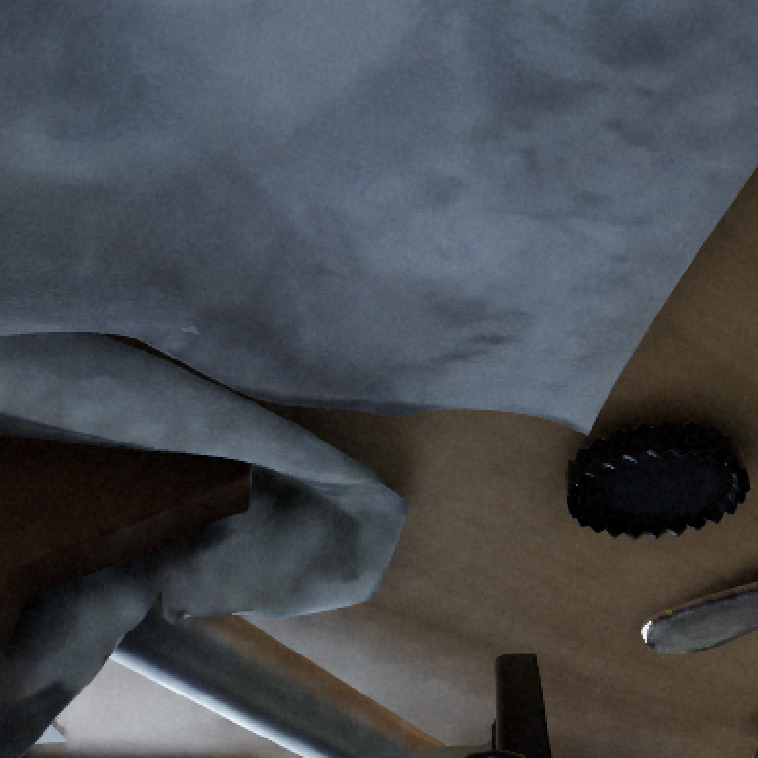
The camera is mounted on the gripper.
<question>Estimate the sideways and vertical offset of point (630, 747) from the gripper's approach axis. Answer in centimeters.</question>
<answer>2cm right; 9cm down</answer>
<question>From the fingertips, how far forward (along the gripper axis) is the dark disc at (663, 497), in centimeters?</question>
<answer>approx. 2cm</answer>
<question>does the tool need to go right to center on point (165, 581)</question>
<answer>no</answer>
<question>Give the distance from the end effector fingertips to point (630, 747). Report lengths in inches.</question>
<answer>approx. 7in</answer>
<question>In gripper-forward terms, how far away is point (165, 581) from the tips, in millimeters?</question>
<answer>approx. 7mm</answer>
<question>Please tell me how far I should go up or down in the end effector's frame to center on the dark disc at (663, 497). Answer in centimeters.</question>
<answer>3cm up</answer>
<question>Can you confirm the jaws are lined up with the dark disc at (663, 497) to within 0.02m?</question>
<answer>no</answer>
